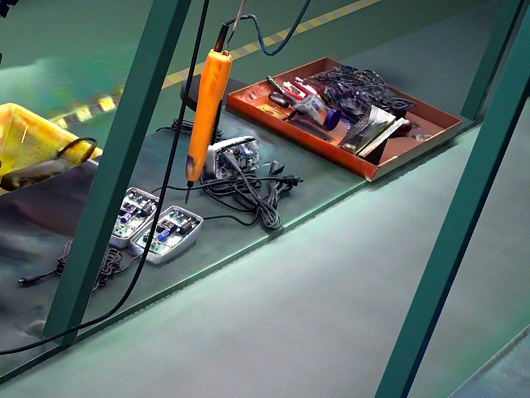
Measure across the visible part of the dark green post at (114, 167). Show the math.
Physical span: about 5.4 cm
Endpoints: (99, 162), (132, 173)
Span in the image = sqrt((132 - 99)^2 + (173 - 162)^2) = 35 px
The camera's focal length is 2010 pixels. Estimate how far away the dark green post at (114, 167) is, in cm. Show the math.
Depth = focal length * physical span / span in the image = 2010 * 5.4 / 35 = 310.1 cm
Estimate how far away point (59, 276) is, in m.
3.37
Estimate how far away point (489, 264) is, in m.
4.12
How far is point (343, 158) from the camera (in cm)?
429.2
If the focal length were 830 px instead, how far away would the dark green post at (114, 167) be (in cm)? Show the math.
Depth = focal length * physical span / span in the image = 830 * 5.4 / 35 = 128.1 cm
